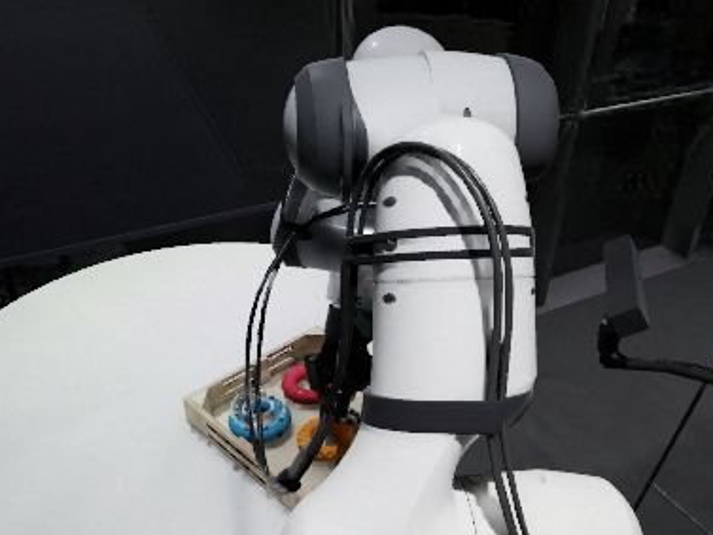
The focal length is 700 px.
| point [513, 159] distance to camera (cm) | 45.3 |
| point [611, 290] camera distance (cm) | 76.0 |
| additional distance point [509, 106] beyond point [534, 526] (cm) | 8.5 |
